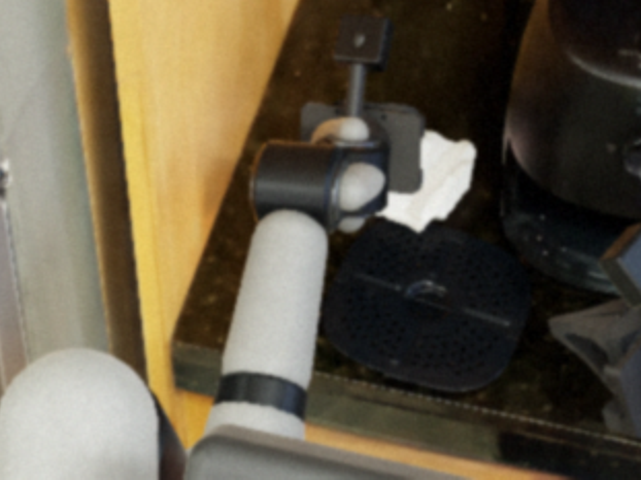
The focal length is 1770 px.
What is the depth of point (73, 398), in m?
0.88
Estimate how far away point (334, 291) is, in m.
1.46
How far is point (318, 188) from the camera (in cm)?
124.8
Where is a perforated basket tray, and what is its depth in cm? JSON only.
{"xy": [444, 287], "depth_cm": 146.5}
